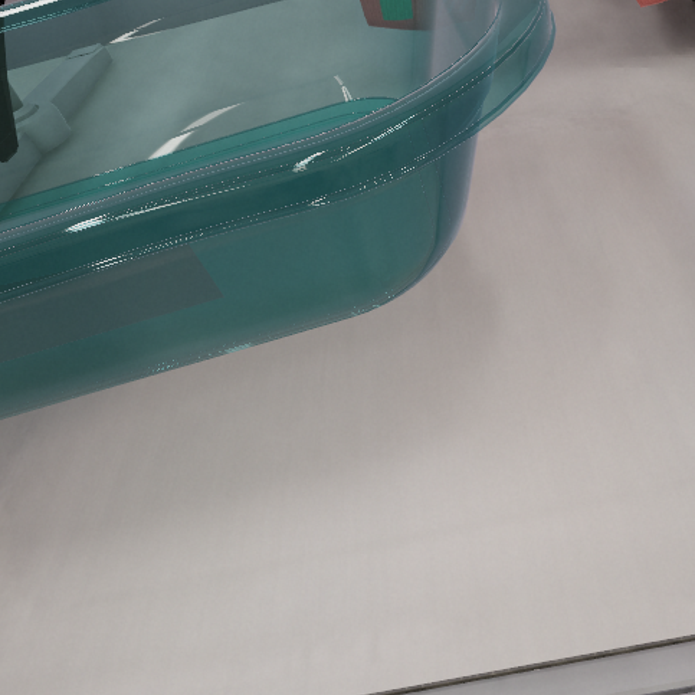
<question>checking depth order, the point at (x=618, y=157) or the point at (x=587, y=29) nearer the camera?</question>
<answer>The point at (x=618, y=157)</answer>
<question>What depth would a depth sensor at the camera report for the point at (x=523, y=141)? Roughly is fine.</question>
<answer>~15 inches</answer>
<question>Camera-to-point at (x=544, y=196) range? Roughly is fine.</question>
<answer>~13 inches</answer>
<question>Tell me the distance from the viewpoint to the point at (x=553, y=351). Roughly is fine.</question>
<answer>~10 inches</answer>
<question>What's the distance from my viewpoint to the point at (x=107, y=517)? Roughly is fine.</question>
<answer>~11 inches</answer>
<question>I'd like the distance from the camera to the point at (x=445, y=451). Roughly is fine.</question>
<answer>~9 inches</answer>
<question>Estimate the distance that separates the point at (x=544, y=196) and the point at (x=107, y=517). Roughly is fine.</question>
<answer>~10 inches</answer>
